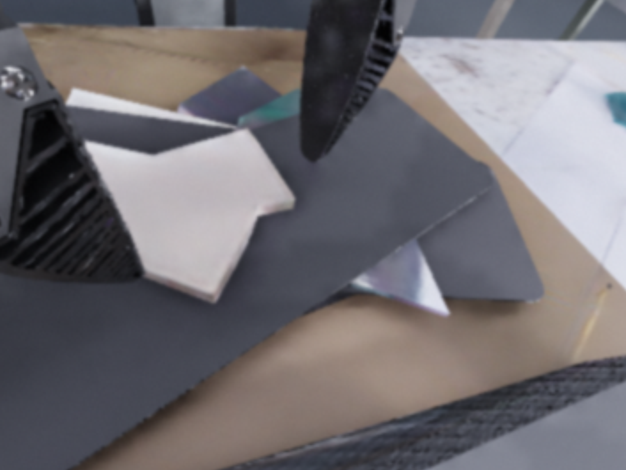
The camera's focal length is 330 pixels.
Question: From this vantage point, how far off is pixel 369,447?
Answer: 4.4 inches

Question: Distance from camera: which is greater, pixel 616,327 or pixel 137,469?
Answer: pixel 616,327

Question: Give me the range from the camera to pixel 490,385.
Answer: 6.2 inches

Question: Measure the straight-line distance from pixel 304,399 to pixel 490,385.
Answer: 3.9 inches

